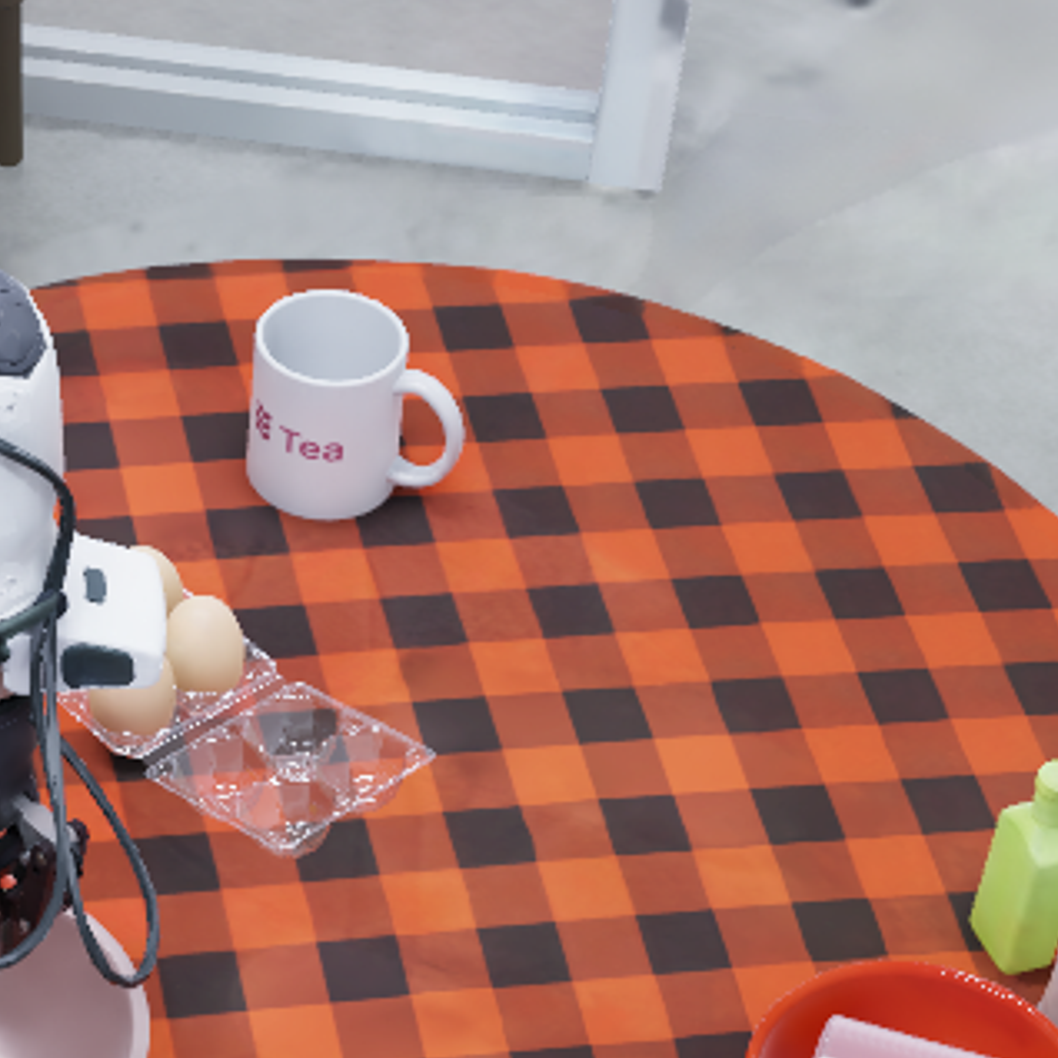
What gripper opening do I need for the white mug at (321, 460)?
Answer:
approximately 0.11 m
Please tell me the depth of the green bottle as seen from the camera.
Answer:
approximately 1.84 m
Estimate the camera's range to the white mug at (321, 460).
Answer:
approximately 2.08 m
